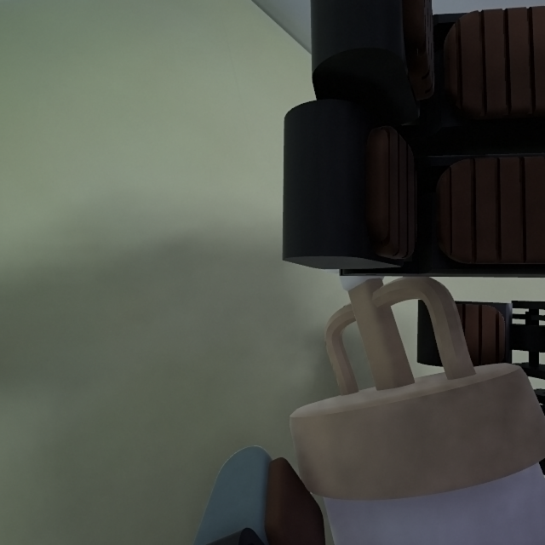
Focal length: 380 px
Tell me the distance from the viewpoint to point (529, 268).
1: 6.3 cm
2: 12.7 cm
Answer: 1: 6.3 cm
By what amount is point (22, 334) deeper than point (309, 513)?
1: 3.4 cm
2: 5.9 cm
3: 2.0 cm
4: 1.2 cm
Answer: 2: 5.9 cm
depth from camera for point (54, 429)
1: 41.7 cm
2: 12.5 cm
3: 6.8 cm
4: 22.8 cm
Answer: 2: 12.5 cm
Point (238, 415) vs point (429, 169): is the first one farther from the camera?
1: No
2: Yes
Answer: 2: Yes
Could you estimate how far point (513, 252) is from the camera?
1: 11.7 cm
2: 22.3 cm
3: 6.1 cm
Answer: 3: 6.1 cm
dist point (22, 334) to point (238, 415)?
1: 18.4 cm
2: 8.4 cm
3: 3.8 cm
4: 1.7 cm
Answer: 2: 8.4 cm
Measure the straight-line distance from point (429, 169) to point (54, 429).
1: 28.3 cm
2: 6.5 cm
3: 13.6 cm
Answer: 3: 13.6 cm
